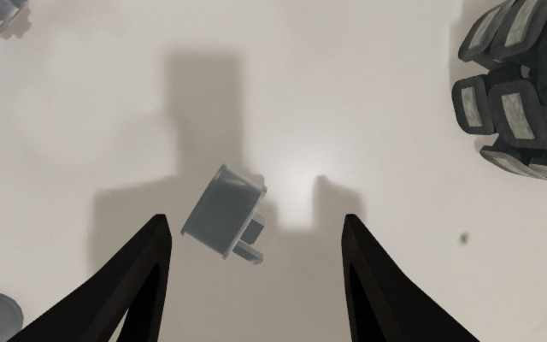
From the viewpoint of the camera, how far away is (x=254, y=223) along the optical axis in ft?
0.465

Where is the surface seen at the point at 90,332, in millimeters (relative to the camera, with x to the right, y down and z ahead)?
(-36, 31, 75)

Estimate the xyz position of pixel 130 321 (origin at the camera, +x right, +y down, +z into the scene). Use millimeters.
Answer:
(-41, 43, 109)

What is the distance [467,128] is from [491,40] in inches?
1.44

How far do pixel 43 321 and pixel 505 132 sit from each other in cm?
14.4

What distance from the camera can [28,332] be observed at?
7.3cm

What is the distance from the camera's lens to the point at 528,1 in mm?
120

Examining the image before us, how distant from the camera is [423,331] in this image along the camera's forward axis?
7.3cm

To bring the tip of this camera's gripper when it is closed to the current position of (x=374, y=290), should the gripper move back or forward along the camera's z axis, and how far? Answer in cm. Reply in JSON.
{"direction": "back", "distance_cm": 3.5}

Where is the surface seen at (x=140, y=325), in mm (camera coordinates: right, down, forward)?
(-38, 44, 108)

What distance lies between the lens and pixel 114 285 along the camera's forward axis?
8.6cm

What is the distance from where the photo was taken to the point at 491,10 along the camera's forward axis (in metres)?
0.149

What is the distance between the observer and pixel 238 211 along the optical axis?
0.443 ft

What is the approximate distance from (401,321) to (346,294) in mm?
45

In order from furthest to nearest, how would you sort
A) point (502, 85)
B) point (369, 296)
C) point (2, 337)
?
1. point (2, 337)
2. point (502, 85)
3. point (369, 296)

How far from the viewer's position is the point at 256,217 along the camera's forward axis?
14.9cm

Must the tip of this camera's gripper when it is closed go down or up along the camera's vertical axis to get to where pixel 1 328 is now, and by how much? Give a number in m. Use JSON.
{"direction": "down", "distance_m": 0.047}

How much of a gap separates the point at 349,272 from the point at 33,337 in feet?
0.264

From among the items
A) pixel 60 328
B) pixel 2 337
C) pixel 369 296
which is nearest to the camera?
pixel 60 328

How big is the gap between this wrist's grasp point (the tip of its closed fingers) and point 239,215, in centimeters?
1.2

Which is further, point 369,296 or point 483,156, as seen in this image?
point 483,156

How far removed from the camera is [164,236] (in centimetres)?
12.0

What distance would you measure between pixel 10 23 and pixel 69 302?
132 mm

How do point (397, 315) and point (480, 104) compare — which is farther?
point (480, 104)

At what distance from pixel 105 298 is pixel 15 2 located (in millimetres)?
132

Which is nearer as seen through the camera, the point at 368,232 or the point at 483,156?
the point at 368,232

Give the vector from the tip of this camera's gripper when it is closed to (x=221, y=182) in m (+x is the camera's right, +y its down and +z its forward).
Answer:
(-0.013, -0.014, 0.011)
